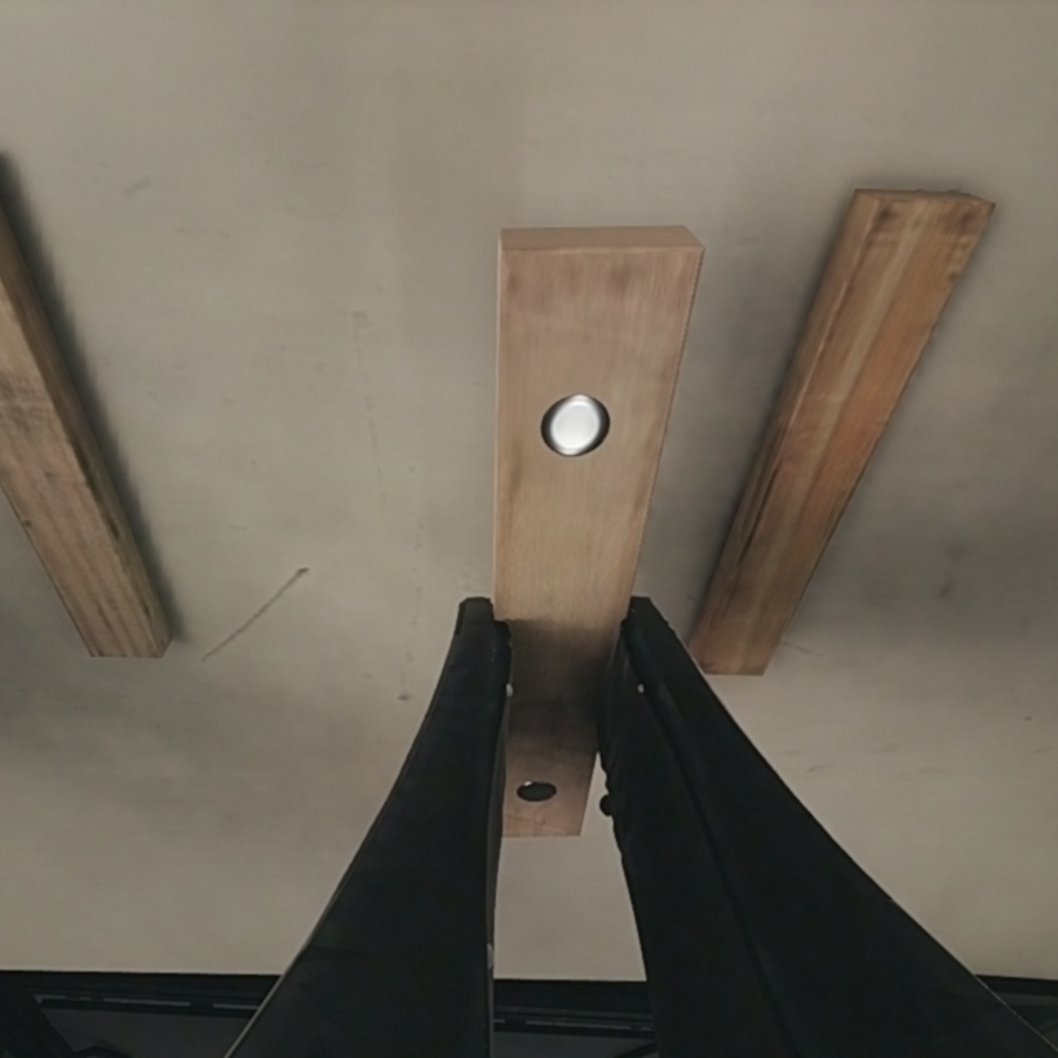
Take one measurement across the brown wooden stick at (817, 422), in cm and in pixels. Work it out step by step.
Actual size ≈ 2.0 cm
Opposite edges: (777, 403), (873, 450)
Size in the image = √((873 - 777)² + (450 - 403)²) = 107 px
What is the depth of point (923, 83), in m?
0.09
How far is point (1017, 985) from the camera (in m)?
0.32
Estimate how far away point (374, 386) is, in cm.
11.9
